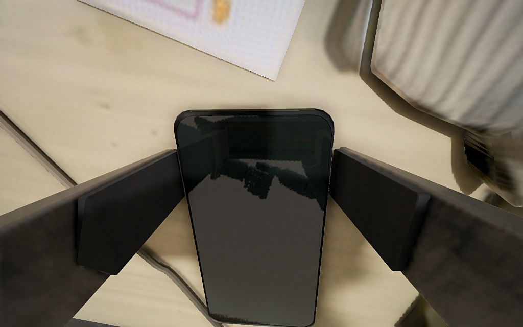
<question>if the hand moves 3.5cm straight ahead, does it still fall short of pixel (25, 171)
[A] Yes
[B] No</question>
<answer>B</answer>
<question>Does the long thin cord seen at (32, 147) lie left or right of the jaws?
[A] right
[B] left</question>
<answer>B</answer>
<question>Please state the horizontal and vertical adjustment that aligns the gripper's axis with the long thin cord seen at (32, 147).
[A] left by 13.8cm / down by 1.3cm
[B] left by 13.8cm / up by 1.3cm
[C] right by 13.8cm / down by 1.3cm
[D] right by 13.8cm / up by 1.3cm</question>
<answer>B</answer>
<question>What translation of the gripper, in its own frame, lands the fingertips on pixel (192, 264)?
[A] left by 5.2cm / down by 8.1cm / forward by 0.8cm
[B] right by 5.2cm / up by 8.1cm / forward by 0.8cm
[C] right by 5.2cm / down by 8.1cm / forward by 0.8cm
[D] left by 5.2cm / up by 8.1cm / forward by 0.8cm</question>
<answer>A</answer>
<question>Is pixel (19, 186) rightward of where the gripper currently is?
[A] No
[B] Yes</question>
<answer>A</answer>
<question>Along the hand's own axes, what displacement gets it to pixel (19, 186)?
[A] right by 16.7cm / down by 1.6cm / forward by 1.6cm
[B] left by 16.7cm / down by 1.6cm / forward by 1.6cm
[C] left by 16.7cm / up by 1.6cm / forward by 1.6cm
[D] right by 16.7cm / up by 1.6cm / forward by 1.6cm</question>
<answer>B</answer>
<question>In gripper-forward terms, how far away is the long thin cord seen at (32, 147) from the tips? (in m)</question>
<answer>0.010m</answer>
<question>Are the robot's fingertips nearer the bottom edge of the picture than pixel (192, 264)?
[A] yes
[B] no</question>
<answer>B</answer>
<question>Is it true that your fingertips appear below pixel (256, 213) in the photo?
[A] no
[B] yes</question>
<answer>A</answer>
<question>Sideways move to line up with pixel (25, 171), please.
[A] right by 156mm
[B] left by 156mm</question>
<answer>B</answer>
